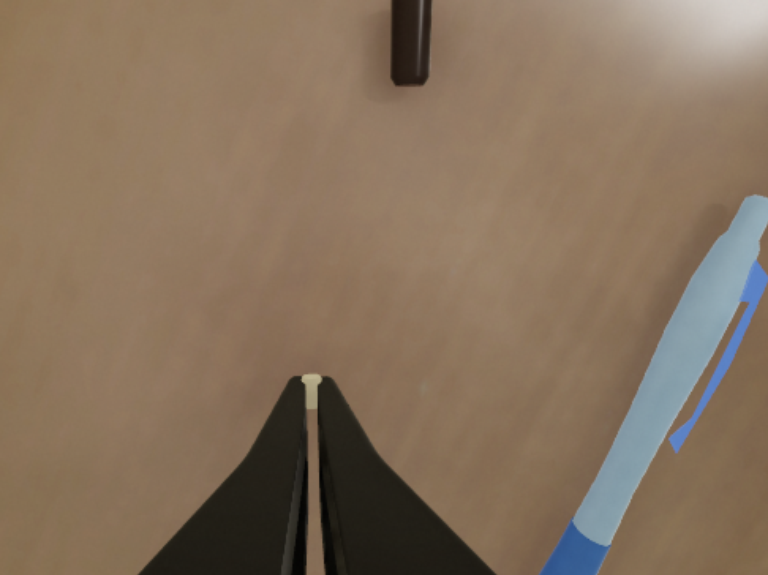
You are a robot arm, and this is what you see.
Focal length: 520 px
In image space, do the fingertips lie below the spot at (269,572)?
No.
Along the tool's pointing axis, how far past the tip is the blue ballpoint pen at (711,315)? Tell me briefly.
That'd be 0.7 cm.
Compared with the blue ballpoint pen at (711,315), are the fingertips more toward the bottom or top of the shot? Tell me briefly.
The fingertips are nearer the bottom of the shot than the blue ballpoint pen at (711,315).
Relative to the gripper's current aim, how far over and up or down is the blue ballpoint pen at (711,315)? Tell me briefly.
Shift it 8.7 cm right and 1.5 cm up.
